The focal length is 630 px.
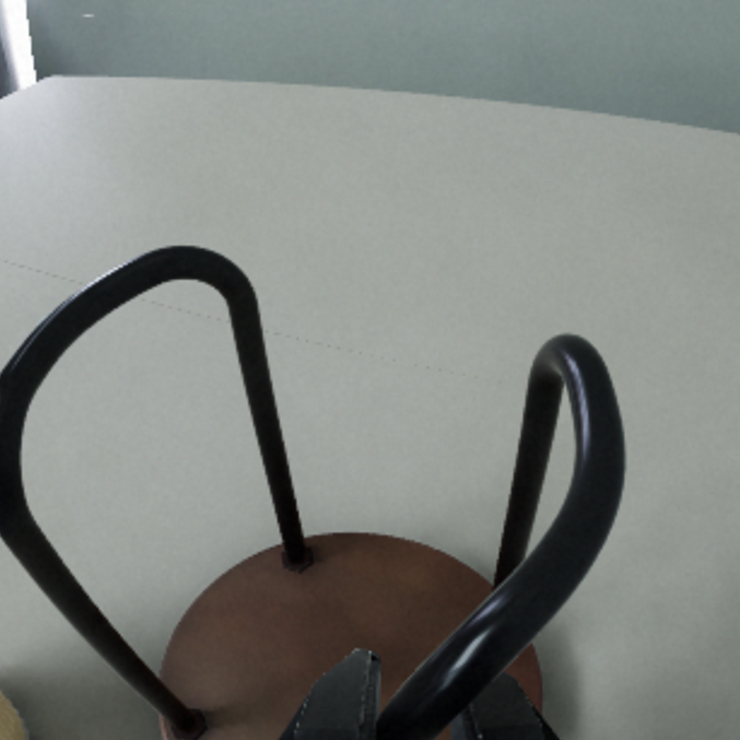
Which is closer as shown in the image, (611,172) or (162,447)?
(162,447)

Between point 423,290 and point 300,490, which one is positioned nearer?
point 300,490

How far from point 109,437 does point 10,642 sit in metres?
0.103

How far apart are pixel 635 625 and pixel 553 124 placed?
45.5cm

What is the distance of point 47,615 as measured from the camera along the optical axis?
0.200m

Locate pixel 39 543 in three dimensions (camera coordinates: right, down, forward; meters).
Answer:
(-0.050, 0.029, 0.087)

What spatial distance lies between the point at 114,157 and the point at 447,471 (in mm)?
415

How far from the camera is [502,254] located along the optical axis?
0.362m

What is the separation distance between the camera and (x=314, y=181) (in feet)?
1.452

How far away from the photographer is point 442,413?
0.892 ft

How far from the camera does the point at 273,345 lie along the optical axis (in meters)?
0.309

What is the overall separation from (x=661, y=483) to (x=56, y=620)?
23.2 cm

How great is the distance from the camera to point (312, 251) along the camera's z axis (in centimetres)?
37.2

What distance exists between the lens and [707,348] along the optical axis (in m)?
0.289

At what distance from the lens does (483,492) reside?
24.0 centimetres

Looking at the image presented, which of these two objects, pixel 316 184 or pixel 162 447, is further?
pixel 316 184

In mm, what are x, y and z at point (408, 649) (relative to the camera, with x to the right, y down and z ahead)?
(10, 80, 169)
